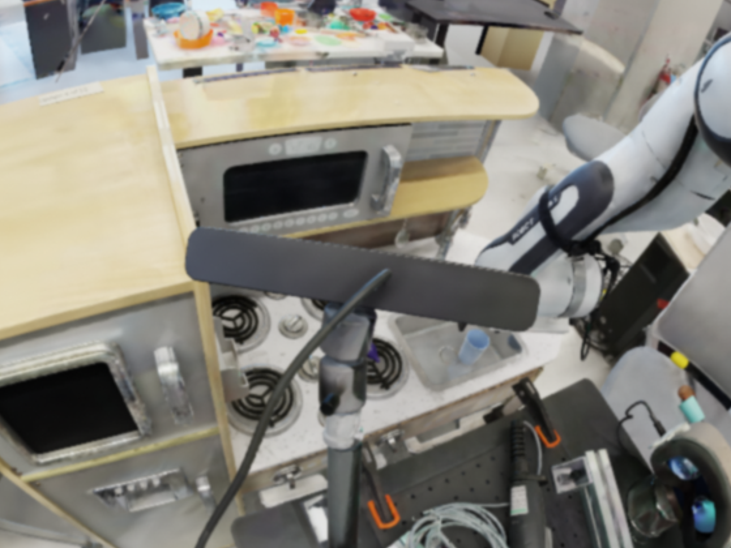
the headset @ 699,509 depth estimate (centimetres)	48.2
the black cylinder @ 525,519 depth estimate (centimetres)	50.2
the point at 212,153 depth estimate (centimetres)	52.5
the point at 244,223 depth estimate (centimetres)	62.8
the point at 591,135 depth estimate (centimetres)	209.3
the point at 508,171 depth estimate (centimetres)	248.9
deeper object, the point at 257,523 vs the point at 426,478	point at 426,478
